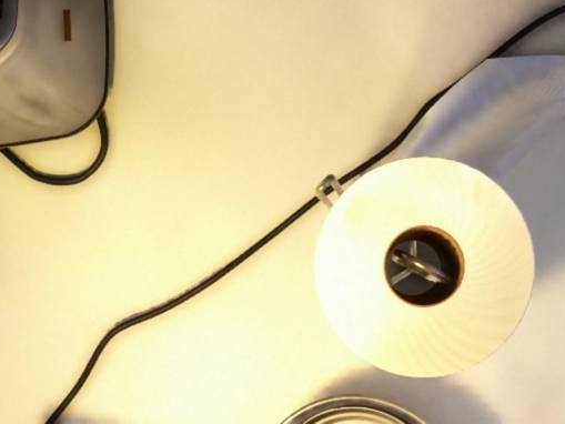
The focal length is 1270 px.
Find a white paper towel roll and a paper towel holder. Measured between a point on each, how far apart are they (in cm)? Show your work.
White paper towel roll: pixel (396, 202), depth ≈ 65.9 cm
Paper towel holder: pixel (420, 265), depth ≈ 66.2 cm
Offset in the image plane ≈ 3.5 cm
Depth offset = 66.2 - 65.9 = 0.3 cm
Straight-line distance = √(offset in the image plane² + depth offset²) = √(3.5² + 0.3²) = 3.5 cm
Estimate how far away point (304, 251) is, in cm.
94.7
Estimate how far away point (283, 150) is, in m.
0.957
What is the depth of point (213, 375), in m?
0.945
